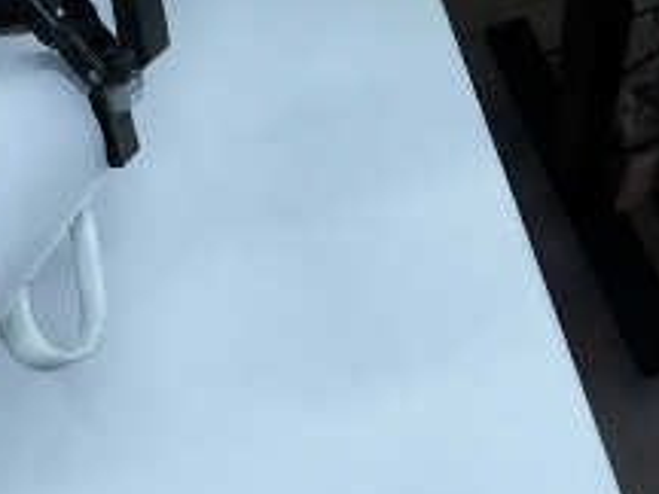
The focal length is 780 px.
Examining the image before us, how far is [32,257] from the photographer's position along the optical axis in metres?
0.277

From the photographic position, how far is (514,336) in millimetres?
431

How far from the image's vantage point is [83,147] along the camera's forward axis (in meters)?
0.313

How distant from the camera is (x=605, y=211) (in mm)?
1135

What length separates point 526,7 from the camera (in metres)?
1.364

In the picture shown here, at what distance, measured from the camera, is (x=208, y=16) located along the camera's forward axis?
0.563m

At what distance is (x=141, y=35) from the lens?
0.302m

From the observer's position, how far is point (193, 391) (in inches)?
18.11

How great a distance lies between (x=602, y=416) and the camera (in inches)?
43.55
